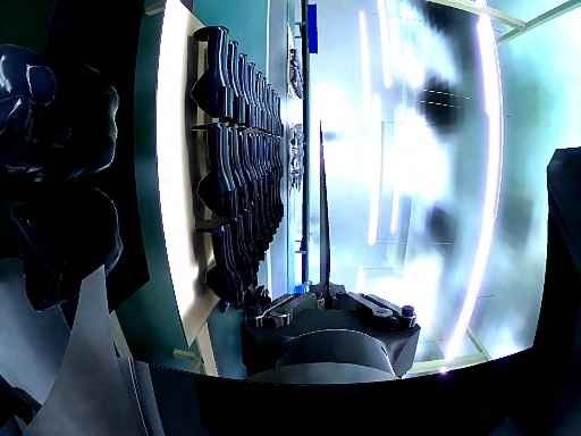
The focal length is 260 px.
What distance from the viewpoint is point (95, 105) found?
1.159 feet

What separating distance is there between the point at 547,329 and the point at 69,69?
0.54 metres

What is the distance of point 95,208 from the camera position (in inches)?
16.38

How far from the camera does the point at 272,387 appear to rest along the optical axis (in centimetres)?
1.5

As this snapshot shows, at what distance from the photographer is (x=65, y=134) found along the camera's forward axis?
0.968 feet

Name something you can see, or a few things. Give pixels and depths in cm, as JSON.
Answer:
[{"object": "black handle", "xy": [224, 267], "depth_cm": 24.5}]

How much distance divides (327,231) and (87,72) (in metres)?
0.51

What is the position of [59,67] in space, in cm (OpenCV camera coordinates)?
(-37.7, -24.5, 25.4)

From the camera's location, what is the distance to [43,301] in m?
0.29

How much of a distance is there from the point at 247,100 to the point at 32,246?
0.42 meters

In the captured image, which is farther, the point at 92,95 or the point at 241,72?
the point at 92,95

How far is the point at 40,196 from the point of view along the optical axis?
30.8 cm

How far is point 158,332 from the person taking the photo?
4.378 feet

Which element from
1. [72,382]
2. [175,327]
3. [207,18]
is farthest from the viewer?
[175,327]

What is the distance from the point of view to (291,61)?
992 millimetres

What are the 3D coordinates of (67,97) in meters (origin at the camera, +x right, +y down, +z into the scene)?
(-0.361, -0.196, 0.280)

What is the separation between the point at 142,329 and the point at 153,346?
169mm

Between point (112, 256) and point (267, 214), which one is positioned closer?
point (267, 214)
